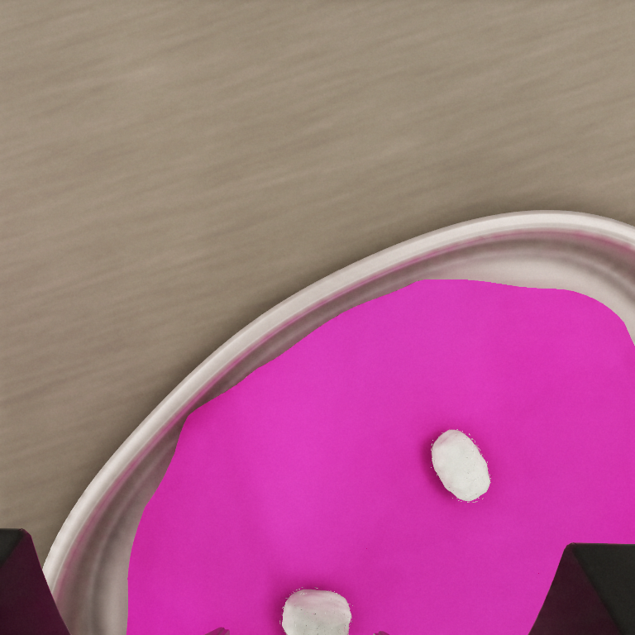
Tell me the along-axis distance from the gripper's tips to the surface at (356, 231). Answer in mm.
61 mm
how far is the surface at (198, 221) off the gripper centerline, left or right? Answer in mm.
left: 29 mm
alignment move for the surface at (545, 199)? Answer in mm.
right: 67 mm, then up: 92 mm
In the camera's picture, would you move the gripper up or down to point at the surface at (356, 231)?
up
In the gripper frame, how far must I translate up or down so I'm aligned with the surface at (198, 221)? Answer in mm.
up: 87 mm
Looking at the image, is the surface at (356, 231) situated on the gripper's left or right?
right
